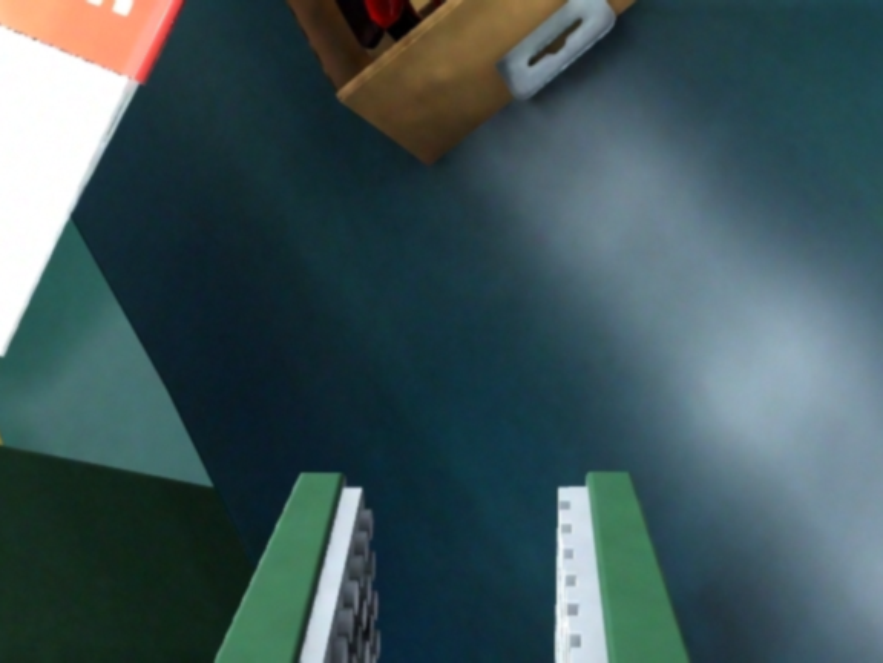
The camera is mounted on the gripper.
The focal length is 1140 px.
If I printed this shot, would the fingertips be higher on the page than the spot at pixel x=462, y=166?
No.
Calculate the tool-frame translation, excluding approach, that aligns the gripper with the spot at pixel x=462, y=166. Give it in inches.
Go 0.6 inches left and 2.3 inches down.
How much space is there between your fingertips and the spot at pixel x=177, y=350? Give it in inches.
Looks like 17.4 inches.
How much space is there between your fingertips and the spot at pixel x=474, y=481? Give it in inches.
Looks like 12.7 inches.
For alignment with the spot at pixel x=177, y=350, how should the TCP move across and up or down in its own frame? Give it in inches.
Go 6.0 inches left and 6.0 inches down.
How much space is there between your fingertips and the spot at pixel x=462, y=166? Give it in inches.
Looks like 14.8 inches.
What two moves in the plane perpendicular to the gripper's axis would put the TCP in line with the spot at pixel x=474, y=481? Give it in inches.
You'd move 0.4 inches left and 6.3 inches down.
